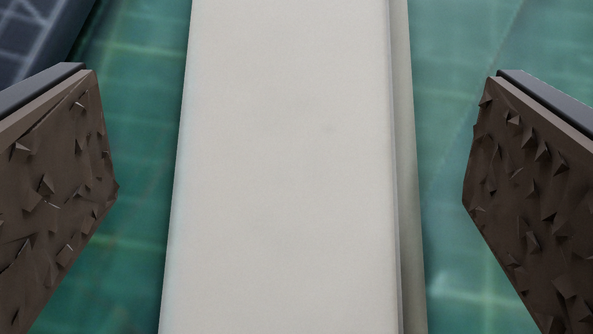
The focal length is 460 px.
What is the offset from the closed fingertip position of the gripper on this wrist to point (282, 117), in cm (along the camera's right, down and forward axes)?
(-0.2, -0.5, 0.9)

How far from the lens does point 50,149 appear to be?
62 mm

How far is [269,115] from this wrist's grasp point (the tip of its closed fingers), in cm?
1.2

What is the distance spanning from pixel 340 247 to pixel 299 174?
0.051ft

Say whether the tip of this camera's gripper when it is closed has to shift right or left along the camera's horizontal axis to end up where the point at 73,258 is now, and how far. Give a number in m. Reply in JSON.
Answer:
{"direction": "left", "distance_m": 0.033}

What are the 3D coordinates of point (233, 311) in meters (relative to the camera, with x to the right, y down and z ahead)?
(-0.011, 0.025, 0.080)

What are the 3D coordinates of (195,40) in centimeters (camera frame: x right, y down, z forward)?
(-2.1, -2.7, 9.8)

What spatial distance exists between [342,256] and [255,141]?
0.03m

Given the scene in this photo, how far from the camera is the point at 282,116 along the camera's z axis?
92 mm

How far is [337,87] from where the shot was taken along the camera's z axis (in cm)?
9.4

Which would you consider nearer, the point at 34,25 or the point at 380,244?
the point at 380,244

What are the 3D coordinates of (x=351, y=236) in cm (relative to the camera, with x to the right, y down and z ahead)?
(1.0, 1.3, 8.4)

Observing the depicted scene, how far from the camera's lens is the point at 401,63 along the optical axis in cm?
10.5

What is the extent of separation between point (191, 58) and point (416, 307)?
6.7 centimetres

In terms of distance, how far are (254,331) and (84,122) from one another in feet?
0.14

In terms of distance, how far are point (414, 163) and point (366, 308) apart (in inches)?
1.30

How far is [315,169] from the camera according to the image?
0.09 metres

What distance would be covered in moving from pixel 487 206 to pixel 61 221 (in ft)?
0.21

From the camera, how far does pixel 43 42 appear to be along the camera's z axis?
107 millimetres

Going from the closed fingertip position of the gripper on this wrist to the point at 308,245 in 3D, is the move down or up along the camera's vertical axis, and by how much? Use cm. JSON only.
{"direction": "down", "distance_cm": 1.9}

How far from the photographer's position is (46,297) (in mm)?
63

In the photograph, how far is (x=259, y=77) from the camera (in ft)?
0.31

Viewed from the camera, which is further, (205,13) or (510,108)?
(205,13)

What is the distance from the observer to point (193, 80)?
9.5 centimetres

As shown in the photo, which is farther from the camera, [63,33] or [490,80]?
[63,33]
